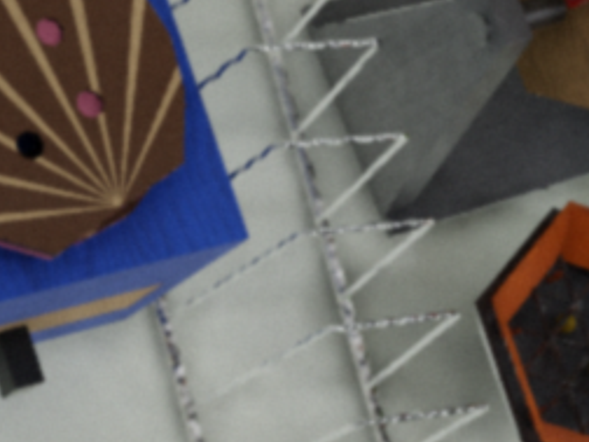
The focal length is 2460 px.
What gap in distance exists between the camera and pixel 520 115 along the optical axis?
106.8 cm

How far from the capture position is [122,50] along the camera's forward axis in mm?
846

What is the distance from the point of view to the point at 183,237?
0.85 meters

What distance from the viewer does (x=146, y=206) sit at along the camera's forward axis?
0.85m

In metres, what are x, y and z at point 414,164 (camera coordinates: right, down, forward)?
(0.049, -0.023, 0.996)

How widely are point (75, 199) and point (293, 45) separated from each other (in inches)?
5.23

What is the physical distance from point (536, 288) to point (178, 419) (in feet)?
0.50

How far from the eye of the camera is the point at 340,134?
1.03 m

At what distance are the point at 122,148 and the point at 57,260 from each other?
0.145 ft

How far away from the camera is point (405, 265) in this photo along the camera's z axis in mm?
1028

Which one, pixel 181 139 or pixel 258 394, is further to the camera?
pixel 258 394

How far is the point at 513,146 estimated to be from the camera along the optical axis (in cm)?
106.2

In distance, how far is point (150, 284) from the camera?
89.2 centimetres

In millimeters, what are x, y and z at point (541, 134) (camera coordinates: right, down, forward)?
(107, -38, 1070)

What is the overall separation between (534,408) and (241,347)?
0.12 meters
